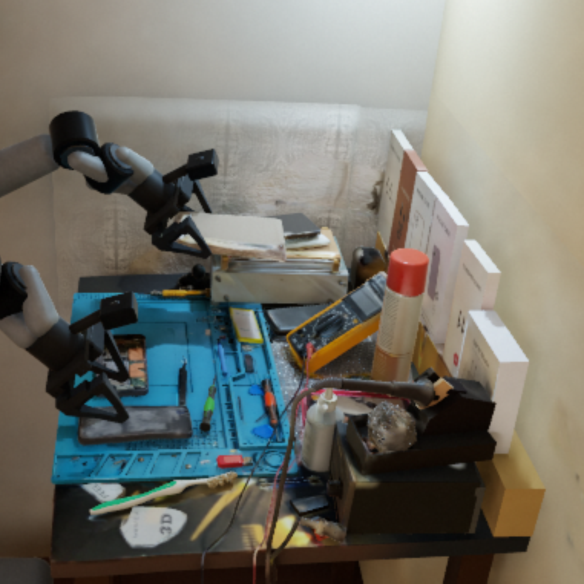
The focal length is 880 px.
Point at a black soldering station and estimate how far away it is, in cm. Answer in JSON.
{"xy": [370, 509], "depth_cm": 97.3}
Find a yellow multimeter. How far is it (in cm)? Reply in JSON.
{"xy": [334, 325], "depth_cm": 129.2}
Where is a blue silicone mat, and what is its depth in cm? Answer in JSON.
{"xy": [173, 339], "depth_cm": 134.3}
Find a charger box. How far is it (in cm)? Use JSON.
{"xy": [482, 331], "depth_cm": 102.8}
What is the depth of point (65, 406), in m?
1.03
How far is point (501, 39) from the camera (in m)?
1.16
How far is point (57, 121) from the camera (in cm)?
118.8
